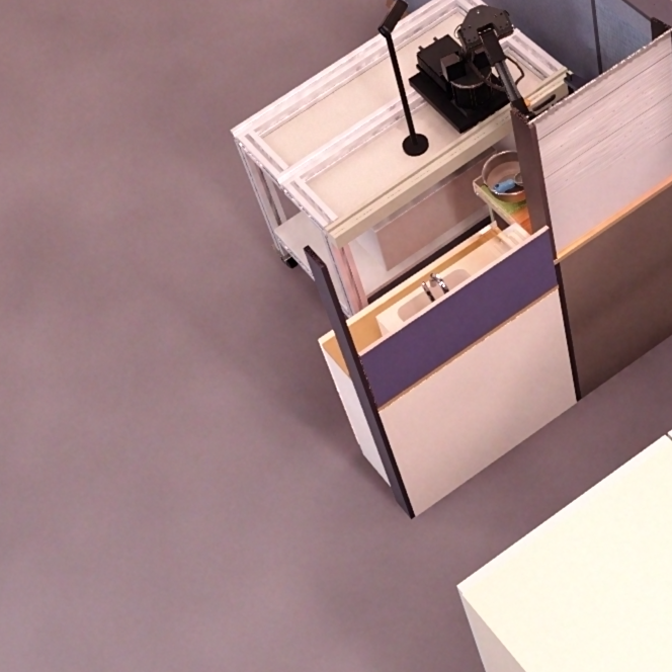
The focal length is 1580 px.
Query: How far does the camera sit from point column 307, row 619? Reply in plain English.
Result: 3.38 meters from the camera.
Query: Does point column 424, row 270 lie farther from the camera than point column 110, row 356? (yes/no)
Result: no
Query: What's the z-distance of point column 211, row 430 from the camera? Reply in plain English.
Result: The depth is 3.72 meters.
